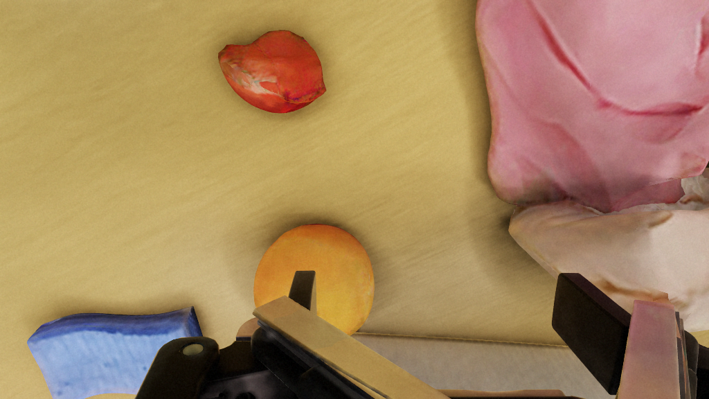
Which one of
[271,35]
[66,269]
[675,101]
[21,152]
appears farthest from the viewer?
[66,269]

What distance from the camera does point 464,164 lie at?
29.1 centimetres

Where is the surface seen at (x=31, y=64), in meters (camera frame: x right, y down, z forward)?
(-0.187, -0.078, 0.257)

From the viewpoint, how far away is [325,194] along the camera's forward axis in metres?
0.296

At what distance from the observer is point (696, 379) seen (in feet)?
0.294

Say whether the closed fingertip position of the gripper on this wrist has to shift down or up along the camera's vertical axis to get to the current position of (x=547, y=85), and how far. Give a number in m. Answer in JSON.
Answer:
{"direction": "up", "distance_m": 0.089}

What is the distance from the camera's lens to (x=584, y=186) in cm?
25.4

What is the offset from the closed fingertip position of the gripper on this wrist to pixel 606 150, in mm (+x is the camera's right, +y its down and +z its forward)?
(96, -55, 50)

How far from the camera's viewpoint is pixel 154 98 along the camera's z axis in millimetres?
267

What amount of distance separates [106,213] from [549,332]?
338 millimetres

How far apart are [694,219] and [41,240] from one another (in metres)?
0.384

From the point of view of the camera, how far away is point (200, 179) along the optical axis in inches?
11.35

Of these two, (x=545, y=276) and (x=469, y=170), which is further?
(x=545, y=276)

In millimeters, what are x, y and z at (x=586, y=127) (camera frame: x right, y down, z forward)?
(116, -36, 221)

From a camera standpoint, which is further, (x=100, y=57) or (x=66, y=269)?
(x=66, y=269)

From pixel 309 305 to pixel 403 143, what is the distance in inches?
6.86

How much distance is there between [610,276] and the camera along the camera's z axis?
0.230 metres

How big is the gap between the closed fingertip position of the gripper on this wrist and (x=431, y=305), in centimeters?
17.5

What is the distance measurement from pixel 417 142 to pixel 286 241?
104 mm

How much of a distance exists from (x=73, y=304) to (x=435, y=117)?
29.0 centimetres

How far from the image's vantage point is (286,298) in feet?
0.363

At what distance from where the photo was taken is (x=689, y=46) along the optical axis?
19.5 cm

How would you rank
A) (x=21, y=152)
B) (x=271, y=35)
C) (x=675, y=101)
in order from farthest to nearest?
(x=21, y=152)
(x=271, y=35)
(x=675, y=101)

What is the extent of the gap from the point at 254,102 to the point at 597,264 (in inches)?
8.02

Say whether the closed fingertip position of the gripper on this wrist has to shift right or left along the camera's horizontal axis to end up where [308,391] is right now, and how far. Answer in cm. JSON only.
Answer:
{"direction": "left", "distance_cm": 3.8}

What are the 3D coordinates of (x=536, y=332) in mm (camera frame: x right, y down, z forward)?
(143, 105, 350)
